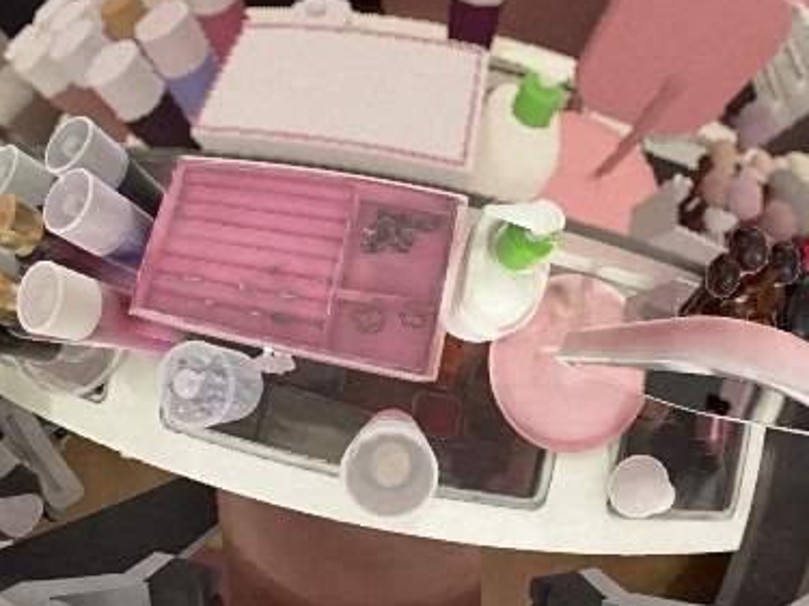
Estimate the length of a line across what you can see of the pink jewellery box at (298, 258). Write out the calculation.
Actual size ≈ 16.0 cm
Edge pixels: (279, 373), (313, 168)
Size in the image = sqrt((313 - 279)^2 + (373 - 168)^2) = 208 px
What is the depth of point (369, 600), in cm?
65.2
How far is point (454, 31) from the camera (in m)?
0.151
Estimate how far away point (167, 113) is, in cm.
25.7
